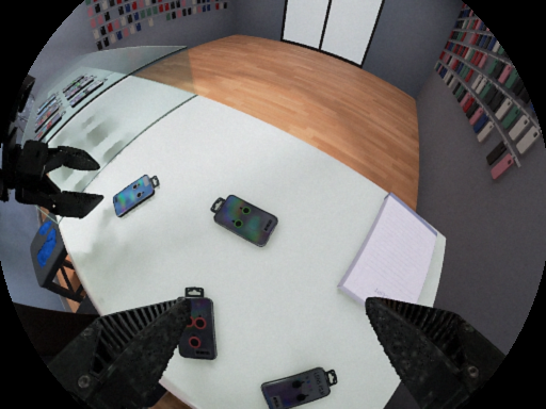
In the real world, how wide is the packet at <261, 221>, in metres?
About 0.056 m across.
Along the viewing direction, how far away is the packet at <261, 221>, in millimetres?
Looks like 293 mm.
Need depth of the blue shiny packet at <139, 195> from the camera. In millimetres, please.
About 293 mm from the camera.
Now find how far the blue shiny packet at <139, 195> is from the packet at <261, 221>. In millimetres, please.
About 232 mm, straight-line.
